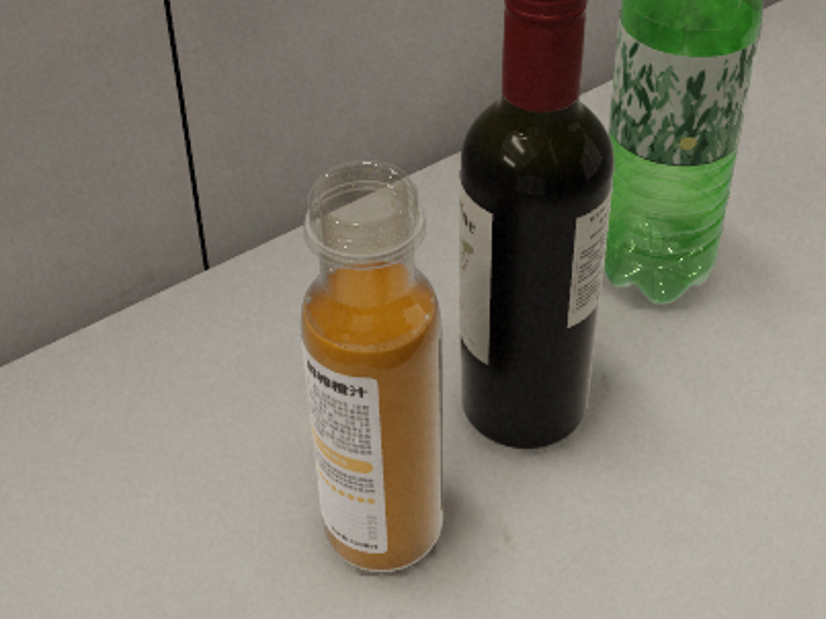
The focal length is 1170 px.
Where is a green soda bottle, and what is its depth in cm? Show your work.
Location: (691, 128)
Endpoints: (617, 46), (752, 72)
Size in the image = sqrt((752 - 617)^2 + (72 - 46)^2) = 137 px
Physical size ≈ 6.0 cm
Distance from the camera = focal length * physical size / size in the image = 1170 * 6.0 / 137 = 51.2 cm
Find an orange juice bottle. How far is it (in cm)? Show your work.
Location: (372, 388)
Endpoints: (305, 365), (442, 365)
Size in the image = 442 - 305 = 137 px
Physical size ≈ 4.9 cm
Distance from the camera = focal length * physical size / size in the image = 1170 * 4.9 / 137 = 41.8 cm
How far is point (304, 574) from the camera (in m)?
0.48
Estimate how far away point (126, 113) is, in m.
0.55
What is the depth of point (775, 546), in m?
0.49
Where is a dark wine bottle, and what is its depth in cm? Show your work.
Location: (546, 216)
Endpoints: (459, 190), (612, 190)
Size in the image = 612 - 459 = 153 px
Physical size ≈ 6.0 cm
Distance from the camera = focal length * physical size / size in the image = 1170 * 6.0 / 153 = 45.9 cm
